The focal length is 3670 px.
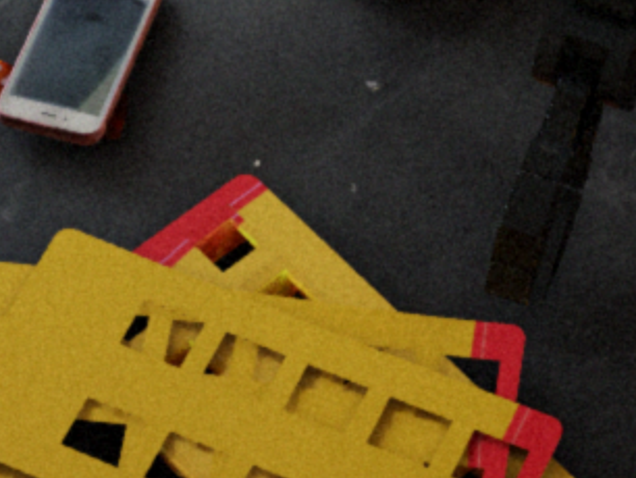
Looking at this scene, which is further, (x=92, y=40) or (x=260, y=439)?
(x=92, y=40)

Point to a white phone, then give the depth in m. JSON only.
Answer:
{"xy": [55, 59], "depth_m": 2.319}

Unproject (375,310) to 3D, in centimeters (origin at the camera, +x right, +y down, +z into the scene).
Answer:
(3.4, 4.3, 220.9)

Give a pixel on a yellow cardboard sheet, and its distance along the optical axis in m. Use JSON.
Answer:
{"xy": [408, 337], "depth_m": 2.198}

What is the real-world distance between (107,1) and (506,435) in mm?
414

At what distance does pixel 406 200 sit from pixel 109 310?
20.7cm

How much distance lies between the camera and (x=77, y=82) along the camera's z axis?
7.572ft

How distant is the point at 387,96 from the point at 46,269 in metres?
0.26

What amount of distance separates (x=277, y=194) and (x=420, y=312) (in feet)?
0.41

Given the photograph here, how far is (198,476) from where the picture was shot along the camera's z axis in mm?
2149

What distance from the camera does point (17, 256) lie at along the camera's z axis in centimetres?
226.2

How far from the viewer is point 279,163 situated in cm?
229.9

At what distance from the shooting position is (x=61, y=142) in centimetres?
230.9

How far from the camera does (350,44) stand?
2350 millimetres

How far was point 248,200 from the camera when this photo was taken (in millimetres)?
2256

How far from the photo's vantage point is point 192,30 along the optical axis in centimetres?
235.7

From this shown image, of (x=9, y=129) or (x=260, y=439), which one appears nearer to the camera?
(x=260, y=439)

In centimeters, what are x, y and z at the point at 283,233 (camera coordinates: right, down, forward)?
(-2.1, -0.3, 224.2)
